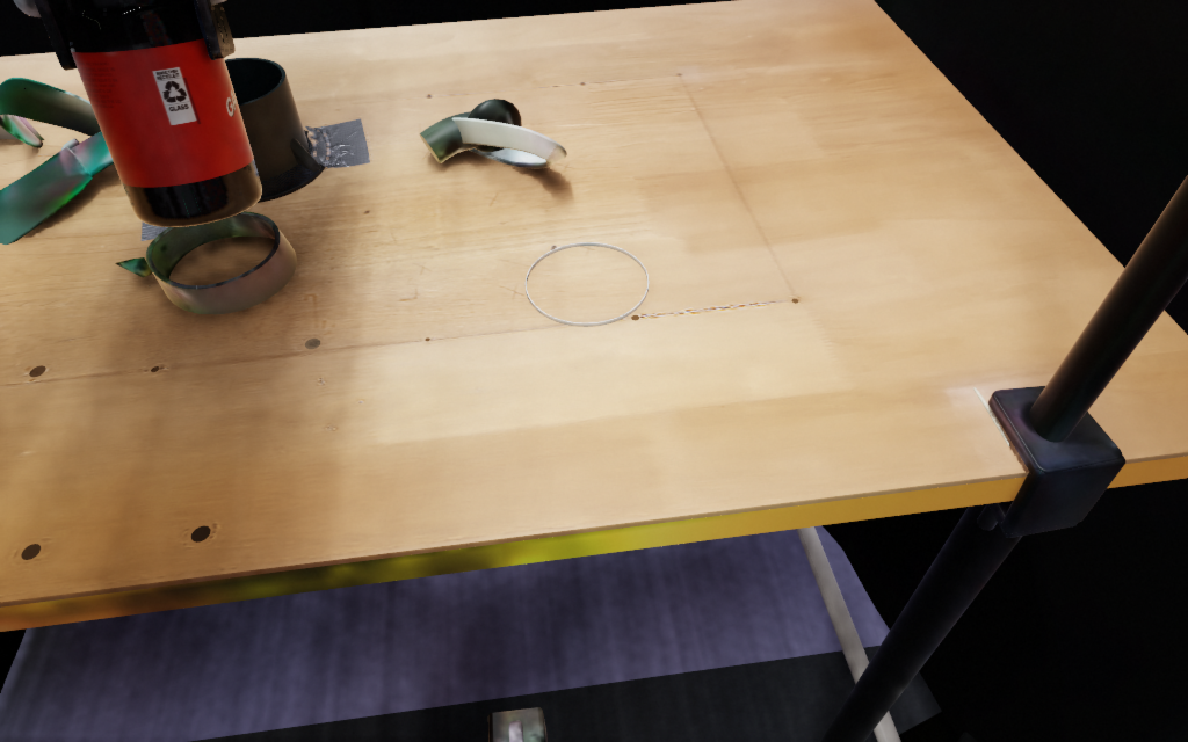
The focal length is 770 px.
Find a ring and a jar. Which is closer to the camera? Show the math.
Ring: at (202, 297), depth ≈ 46.9 cm
Jar: at (160, 117), depth ≈ 40.2 cm
Depths: 40.2 < 46.9
Closer to the camera: jar
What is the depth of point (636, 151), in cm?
60.2
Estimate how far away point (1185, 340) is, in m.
0.453
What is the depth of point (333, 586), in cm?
38.2
